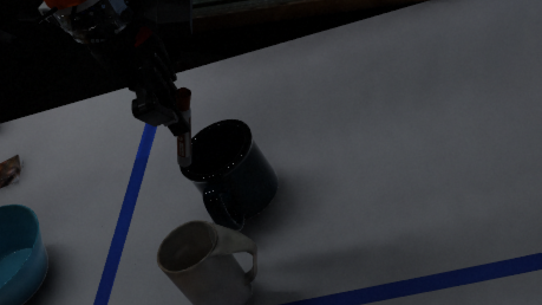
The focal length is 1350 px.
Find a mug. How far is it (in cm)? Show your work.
Pixel: (195, 244)
Opposite edges: (176, 227), (249, 300)
Span in the image = √((249 − 176)² + (300 − 227)²) = 103 px
True span ≈ 12.5 cm
Distance = focal length × true span / span in the image = 1350 × 12.5 / 103 = 163.8 cm
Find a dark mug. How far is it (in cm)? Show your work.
Pixel: (239, 177)
Opposite edges: (202, 129), (256, 213)
Span in the image = √((256 − 202)² + (213 − 129)²) = 100 px
True span ≈ 13.3 cm
Distance = focal length × true span / span in the image = 1350 × 13.3 / 100 = 179.6 cm
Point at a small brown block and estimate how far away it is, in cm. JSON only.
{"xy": [10, 176], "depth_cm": 206.9}
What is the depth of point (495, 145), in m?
1.636
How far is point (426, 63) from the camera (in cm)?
180.6
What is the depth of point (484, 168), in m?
1.619
